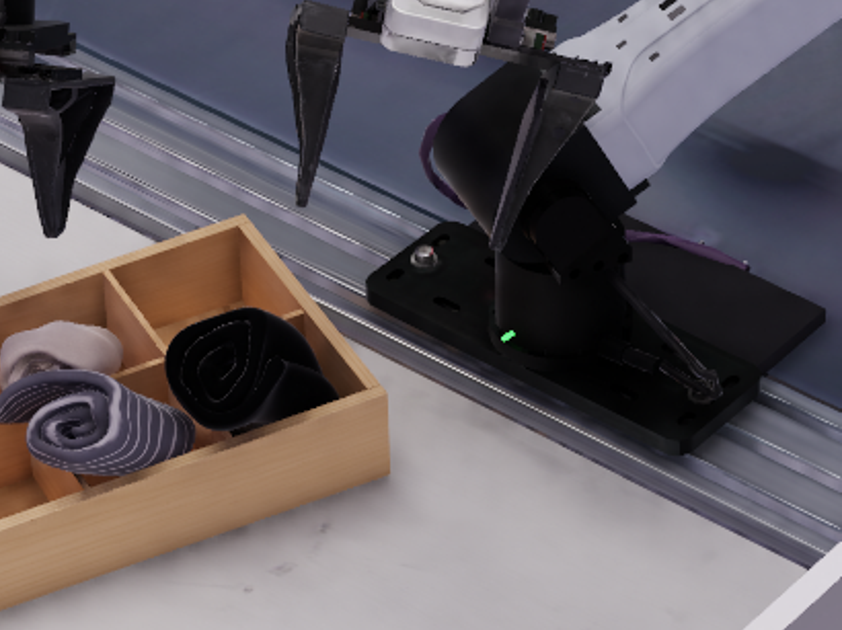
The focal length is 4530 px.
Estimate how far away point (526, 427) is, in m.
2.218
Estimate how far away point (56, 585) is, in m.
2.112
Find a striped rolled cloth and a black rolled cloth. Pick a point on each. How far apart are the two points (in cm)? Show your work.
Striped rolled cloth: at (74, 409), depth ≈ 208.6 cm
Black rolled cloth: at (245, 364), depth ≈ 211.2 cm
Gap across the image ≈ 8.1 cm
Depth gap = 211.2 - 208.6 = 2.6 cm
Straight-line distance = √(gap across the image² + depth gap²) = √(8.1² + 2.6²) = 8.5 cm
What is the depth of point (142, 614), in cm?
210.0
